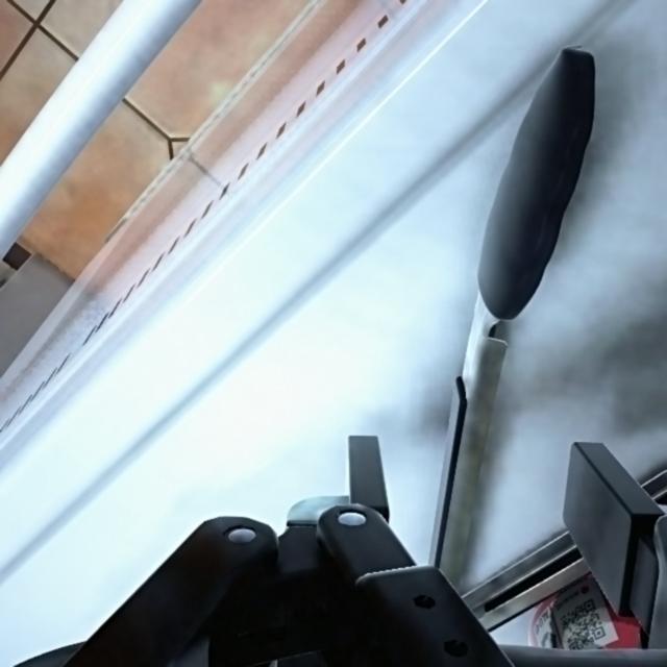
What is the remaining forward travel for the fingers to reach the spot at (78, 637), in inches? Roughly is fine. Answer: 2 inches along the approach axis.
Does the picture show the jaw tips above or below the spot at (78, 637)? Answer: The jaw tips appear above the spot at (78, 637) in the picture.
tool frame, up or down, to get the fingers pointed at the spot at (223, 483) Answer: It's down.
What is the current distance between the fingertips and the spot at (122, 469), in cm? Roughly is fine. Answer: The spot at (122, 469) is 10 centimetres away.
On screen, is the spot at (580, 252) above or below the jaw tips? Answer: The spot at (580, 252) appears above the jaw tips in the image.
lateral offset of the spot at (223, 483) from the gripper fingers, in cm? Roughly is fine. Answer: Estimate: 7 centimetres left.
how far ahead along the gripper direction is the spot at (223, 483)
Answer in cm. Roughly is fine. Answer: That'd be 4 centimetres.
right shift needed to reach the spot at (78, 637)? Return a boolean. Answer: false
